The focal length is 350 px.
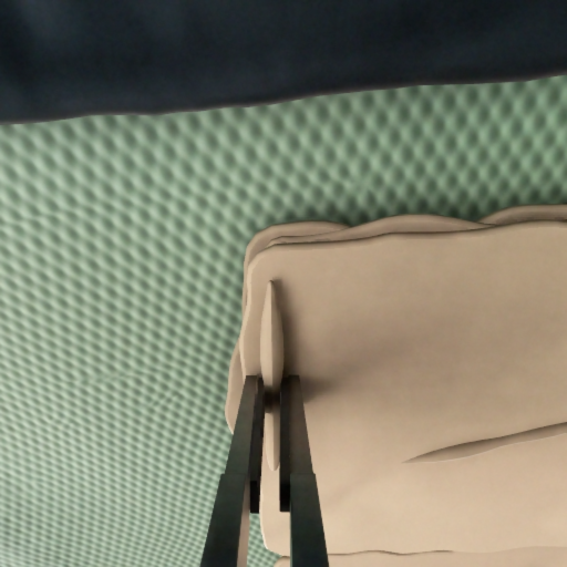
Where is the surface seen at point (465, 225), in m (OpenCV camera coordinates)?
(0.055, -0.018, 0.106)

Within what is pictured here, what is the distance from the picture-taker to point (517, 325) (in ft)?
0.401

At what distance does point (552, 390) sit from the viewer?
0.456ft

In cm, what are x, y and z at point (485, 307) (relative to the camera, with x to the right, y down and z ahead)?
(6.8, 0.8, 11.8)

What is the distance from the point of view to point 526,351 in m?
0.129

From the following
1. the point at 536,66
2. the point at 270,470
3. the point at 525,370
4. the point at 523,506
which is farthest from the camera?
the point at 523,506

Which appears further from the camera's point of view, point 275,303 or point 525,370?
point 525,370

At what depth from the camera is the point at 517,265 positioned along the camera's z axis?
11.0cm

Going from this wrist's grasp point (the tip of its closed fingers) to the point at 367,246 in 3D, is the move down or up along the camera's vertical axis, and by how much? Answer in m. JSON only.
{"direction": "up", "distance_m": 0.053}

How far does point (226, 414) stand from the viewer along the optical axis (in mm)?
155

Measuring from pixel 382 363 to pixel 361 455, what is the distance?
5.5cm

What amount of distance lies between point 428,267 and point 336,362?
0.048m

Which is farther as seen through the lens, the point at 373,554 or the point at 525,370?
the point at 373,554

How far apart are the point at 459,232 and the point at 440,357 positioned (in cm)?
4.9

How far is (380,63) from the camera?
0.057 meters

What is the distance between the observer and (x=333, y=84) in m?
0.060

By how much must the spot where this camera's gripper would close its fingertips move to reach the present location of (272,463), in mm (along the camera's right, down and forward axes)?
(0, 37, 16)

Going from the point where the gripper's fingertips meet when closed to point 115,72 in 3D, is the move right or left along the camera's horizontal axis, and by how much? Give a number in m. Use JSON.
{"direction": "left", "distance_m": 0.022}

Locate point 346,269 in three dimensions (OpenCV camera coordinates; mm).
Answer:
(20, -4, 110)

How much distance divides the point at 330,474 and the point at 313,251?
4.55 inches

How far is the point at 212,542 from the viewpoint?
0.261ft

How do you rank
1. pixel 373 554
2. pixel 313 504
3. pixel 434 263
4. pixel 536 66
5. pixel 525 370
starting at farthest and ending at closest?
1. pixel 373 554
2. pixel 525 370
3. pixel 434 263
4. pixel 313 504
5. pixel 536 66

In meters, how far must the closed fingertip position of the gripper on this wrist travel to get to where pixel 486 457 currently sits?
0.109

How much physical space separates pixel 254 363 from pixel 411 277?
0.063 meters

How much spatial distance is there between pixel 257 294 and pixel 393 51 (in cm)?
7.6

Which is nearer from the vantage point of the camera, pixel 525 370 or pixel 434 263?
pixel 434 263

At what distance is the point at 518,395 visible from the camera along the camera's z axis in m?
0.140
